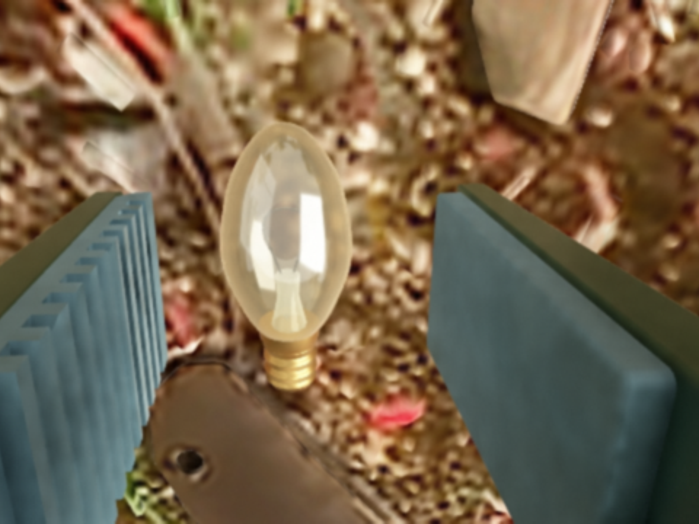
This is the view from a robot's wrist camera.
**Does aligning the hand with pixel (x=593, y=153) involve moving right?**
yes

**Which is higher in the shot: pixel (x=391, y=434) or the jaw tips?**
the jaw tips

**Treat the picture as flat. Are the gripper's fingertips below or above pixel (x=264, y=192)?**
below

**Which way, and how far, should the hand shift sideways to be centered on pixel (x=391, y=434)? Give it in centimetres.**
right: 2.0 cm

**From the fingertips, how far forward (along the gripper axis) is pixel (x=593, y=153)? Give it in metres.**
0.025 m

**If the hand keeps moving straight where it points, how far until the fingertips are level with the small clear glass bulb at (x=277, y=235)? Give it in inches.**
0.2 in

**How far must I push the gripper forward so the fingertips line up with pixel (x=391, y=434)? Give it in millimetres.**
25 mm

